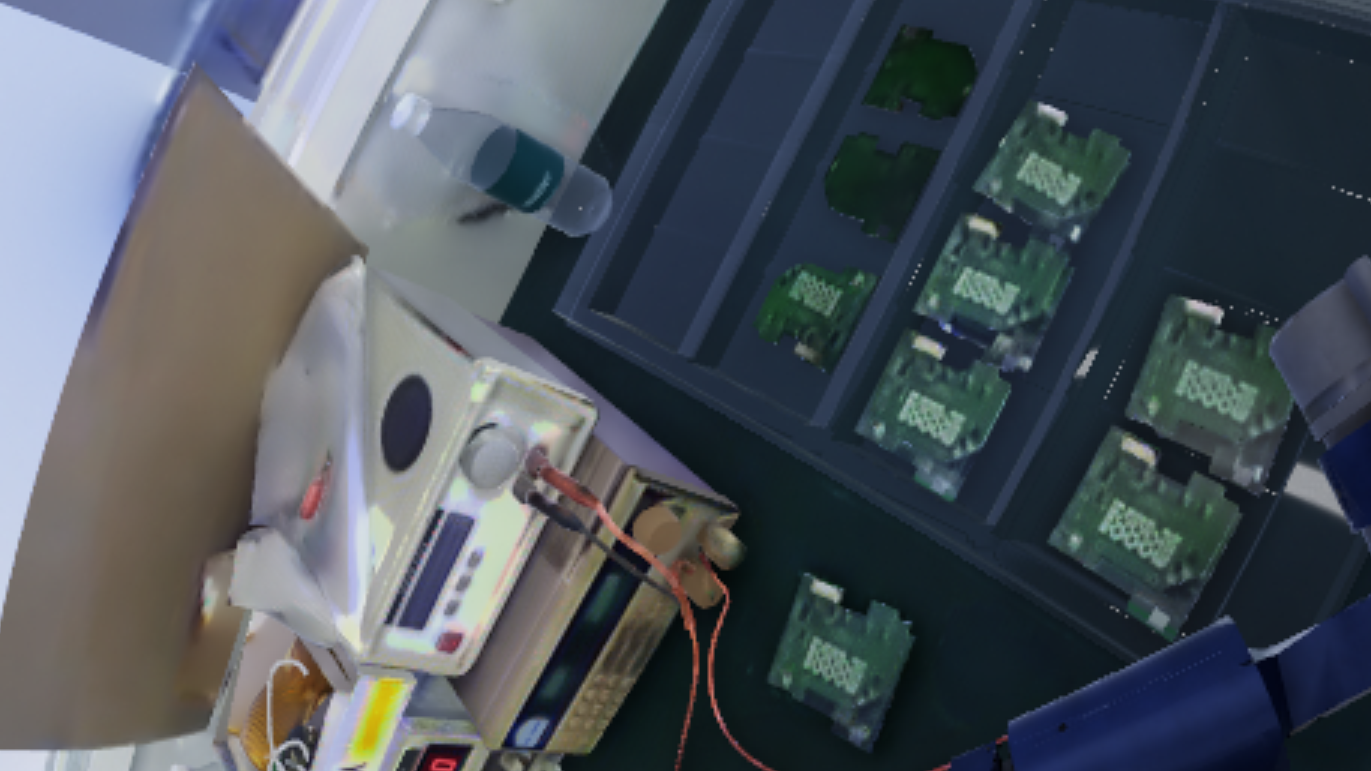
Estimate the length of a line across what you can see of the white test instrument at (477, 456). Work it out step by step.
Actual size ≈ 22.9 cm
Endpoints: (470, 668), (483, 324)
Apparent size = √((483 − 470)² + (668 − 324)²) = 344 px
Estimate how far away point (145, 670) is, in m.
0.71
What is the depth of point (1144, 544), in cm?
39.5
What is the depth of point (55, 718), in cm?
67.7
